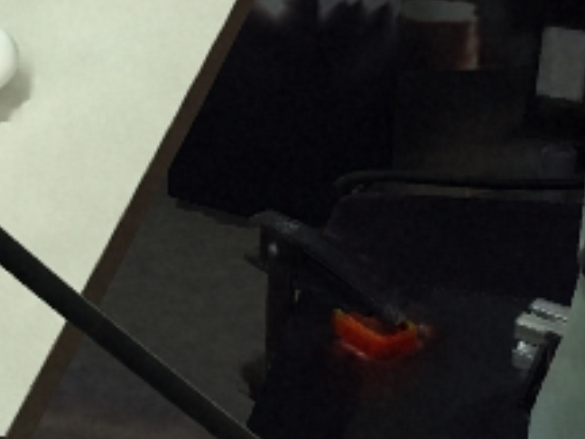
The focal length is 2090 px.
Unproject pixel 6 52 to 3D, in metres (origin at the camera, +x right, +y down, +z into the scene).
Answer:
(-0.160, -0.094, 1.170)

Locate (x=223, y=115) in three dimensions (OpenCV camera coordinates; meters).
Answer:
(-0.085, -0.128, 2.580)

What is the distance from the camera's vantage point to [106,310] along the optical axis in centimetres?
245.4

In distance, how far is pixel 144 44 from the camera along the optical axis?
1.234 meters

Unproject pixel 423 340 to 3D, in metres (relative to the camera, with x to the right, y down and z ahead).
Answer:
(0.063, 0.058, 1.017)

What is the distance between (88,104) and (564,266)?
0.900 ft

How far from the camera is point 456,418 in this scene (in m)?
0.956

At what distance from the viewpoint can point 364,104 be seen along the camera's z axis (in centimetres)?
263.7

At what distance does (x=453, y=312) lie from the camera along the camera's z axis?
104.2 cm

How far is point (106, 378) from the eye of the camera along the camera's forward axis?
7.629 ft

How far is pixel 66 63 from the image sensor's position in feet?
3.957

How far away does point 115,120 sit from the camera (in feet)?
3.749

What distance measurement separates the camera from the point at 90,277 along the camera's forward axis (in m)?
0.994
